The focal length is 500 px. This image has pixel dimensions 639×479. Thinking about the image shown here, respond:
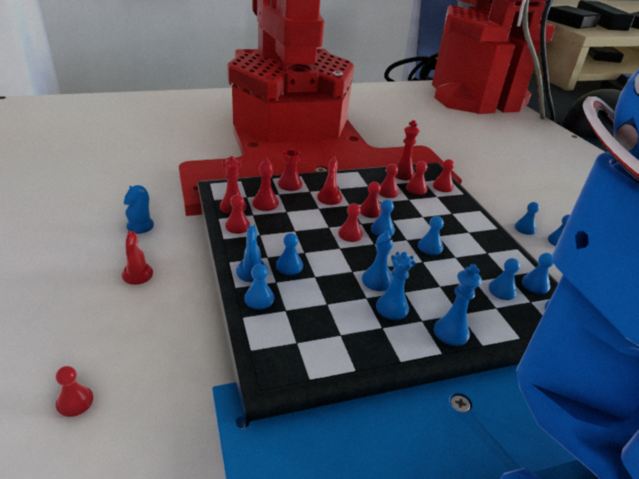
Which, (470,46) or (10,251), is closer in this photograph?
(10,251)

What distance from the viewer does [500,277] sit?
10.62 inches

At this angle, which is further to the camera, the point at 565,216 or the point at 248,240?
the point at 565,216

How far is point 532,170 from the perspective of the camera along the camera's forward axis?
0.434 metres

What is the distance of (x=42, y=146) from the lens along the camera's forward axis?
0.401 m

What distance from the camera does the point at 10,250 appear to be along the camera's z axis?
29.7 centimetres

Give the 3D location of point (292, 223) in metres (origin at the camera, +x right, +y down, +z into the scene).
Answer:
(-0.017, -0.010, 0.312)

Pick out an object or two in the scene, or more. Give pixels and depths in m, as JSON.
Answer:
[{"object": "blue king", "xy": [455, 333], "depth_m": 0.238}, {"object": "red pawn", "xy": [442, 185], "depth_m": 0.357}, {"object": "red rook", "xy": [284, 183], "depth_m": 0.342}, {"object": "red knight", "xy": [329, 195], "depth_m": 0.330}, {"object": "blue chessman", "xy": [393, 311], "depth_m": 0.250}, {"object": "blue pawn", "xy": [433, 244], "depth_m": 0.295}]

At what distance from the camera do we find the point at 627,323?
10.3cm

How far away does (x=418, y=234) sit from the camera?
0.314 meters

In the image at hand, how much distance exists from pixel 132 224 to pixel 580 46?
1.905ft

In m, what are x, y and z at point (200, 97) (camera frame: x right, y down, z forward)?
(-0.120, -0.144, 0.509)

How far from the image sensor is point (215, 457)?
0.669 feet

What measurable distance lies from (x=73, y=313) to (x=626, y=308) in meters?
0.249

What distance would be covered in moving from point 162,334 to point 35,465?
0.253 feet

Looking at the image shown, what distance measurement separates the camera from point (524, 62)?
1.671 feet

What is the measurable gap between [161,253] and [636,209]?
0.261 metres

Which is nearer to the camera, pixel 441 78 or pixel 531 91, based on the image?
pixel 441 78
